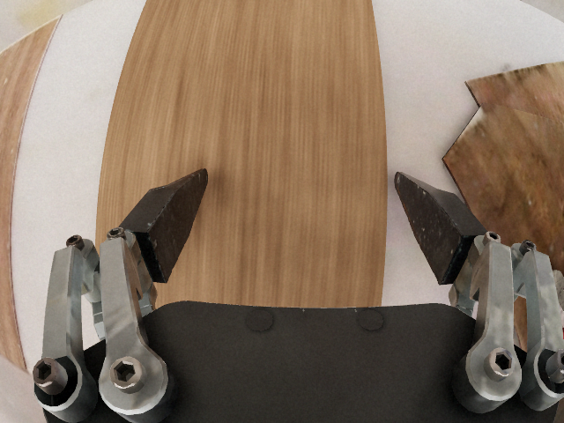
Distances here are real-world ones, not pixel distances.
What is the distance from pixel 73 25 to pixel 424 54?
27.4 cm

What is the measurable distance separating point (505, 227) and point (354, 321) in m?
0.125

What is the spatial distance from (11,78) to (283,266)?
0.309 m

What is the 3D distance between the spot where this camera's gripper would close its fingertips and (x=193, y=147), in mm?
55

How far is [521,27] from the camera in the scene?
12.3cm

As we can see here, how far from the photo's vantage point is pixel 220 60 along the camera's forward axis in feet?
0.443

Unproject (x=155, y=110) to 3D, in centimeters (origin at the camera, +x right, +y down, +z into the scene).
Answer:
(-7.0, -5.6, 13.6)

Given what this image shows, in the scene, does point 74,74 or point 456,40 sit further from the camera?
point 74,74

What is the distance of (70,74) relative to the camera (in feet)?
0.491

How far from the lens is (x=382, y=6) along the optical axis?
5.21 inches

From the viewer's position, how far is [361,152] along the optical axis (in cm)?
12.5

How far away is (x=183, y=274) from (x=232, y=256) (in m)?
0.027

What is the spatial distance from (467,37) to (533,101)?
0.197 feet

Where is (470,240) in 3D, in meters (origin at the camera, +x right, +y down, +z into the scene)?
(0.056, 0.008, 0.069)

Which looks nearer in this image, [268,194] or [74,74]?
[268,194]

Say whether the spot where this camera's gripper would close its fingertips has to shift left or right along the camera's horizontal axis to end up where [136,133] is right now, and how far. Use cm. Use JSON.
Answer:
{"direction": "left", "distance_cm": 9.1}

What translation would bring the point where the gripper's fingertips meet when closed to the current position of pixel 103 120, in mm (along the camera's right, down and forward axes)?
(-120, -36, 11)

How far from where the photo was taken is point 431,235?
8.8 cm

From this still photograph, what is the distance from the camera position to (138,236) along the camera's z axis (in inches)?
2.84

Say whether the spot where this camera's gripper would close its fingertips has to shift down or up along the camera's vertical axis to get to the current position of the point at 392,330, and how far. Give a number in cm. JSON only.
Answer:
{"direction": "down", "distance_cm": 4.2}

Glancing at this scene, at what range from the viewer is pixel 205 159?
0.132 metres

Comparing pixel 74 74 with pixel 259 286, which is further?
pixel 74 74

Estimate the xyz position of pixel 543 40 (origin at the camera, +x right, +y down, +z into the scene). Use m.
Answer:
(0.208, -0.135, 0.121)

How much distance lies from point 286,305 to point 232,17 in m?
0.163

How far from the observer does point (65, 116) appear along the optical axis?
147 millimetres
